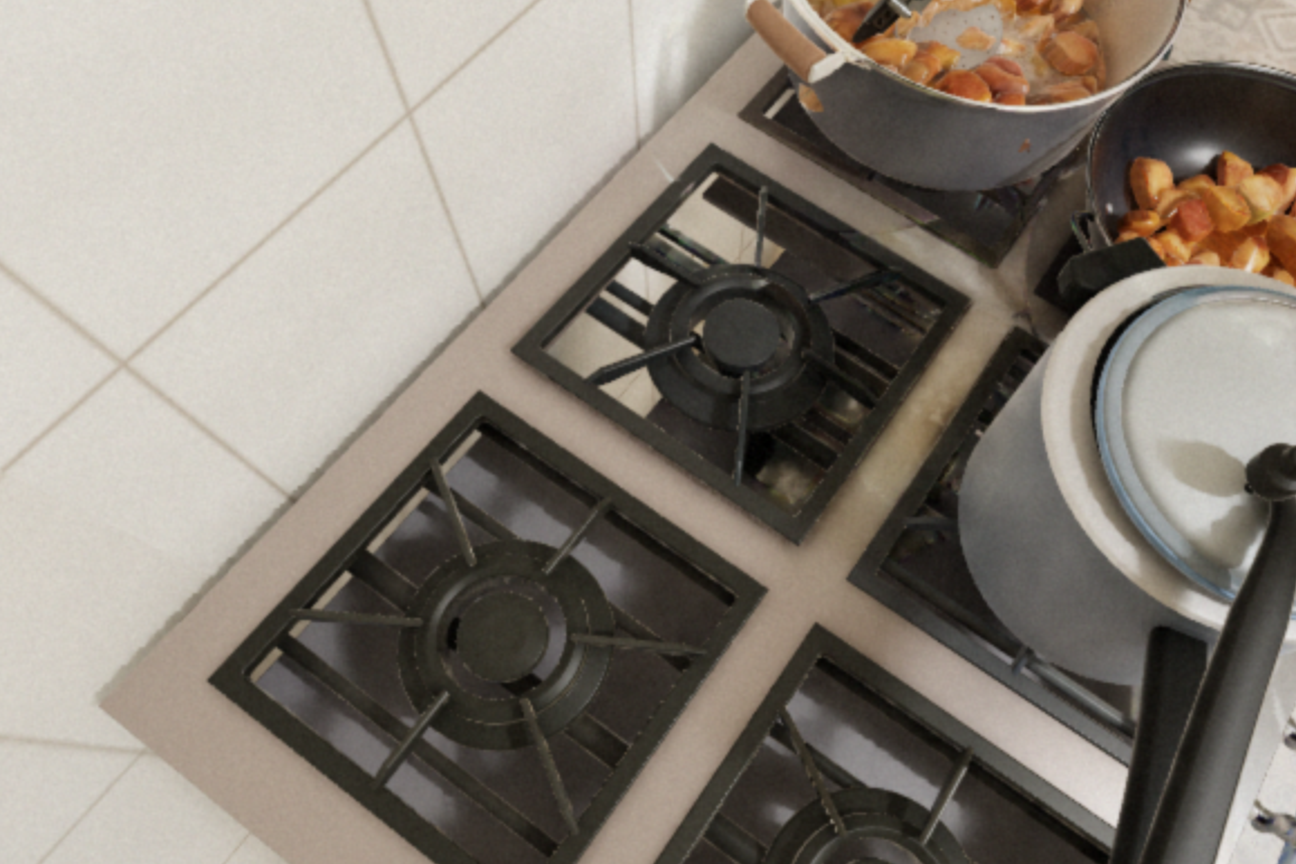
Prompt: Would you mind estimating how wide the black burner grate @ [529, 354] is in centimetres? Return JSON.
Response: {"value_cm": 30.5}

Prompt: Estimate depth: the black burner grate @ [529, 354]. (in centimetres) Return JSON.
Response: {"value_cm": 73.0}

Prompt: Estimate how far the pressure cooker lid @ [1292, 520] lies from the black burner grate @ [529, 354] in the physical scene. (in centimetres) Return JSON.
Response: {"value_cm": 57.7}

